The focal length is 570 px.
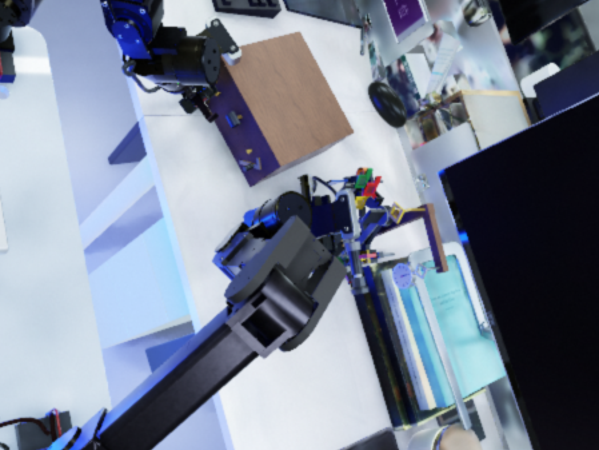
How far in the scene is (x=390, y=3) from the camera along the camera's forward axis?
4.110 ft

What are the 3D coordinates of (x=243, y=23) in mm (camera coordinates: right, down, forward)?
(-109, -390, 1101)

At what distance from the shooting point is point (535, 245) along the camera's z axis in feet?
2.901

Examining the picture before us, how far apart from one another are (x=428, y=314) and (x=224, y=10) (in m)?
0.676

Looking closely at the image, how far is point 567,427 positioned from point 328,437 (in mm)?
374

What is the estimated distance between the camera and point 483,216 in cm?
94.9

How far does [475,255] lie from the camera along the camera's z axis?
38.26 inches

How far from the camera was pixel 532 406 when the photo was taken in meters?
0.927

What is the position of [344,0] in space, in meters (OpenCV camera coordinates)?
(0.103, -0.508, 1.296)

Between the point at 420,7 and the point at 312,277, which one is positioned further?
the point at 420,7

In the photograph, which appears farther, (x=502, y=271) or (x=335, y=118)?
(x=335, y=118)

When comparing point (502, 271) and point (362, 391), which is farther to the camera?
point (362, 391)

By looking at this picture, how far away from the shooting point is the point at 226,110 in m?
0.954

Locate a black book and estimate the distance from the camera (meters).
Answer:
[370,333], 1.033 meters

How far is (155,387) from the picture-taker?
56.9 centimetres

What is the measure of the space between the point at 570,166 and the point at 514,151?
3.55 inches

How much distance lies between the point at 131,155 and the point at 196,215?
81.6 centimetres

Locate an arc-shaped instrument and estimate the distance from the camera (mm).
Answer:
(364, 175), 918 mm

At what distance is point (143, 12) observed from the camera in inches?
26.67
